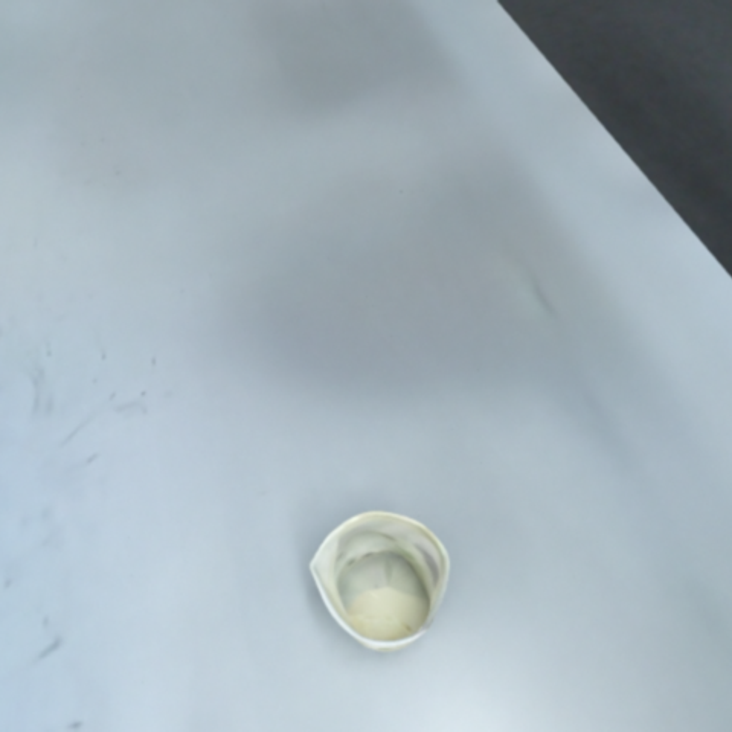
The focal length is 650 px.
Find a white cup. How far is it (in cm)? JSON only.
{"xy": [378, 607], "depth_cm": 39.5}
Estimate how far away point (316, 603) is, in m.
0.403
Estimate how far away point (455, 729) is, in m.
0.359
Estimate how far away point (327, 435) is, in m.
0.470
